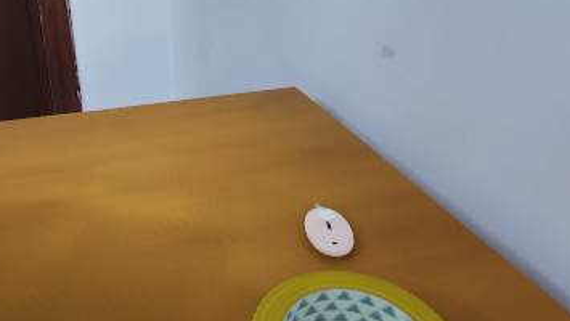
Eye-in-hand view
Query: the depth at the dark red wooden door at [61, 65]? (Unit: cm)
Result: 143.9
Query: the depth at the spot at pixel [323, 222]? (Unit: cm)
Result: 42.9
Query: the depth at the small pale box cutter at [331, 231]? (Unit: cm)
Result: 41.8
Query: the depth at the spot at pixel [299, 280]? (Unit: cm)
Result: 31.6
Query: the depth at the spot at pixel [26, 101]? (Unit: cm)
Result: 161.2
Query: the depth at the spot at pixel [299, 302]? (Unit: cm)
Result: 30.3
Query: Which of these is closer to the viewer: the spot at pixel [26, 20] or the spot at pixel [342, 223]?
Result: spot at pixel [342, 223]
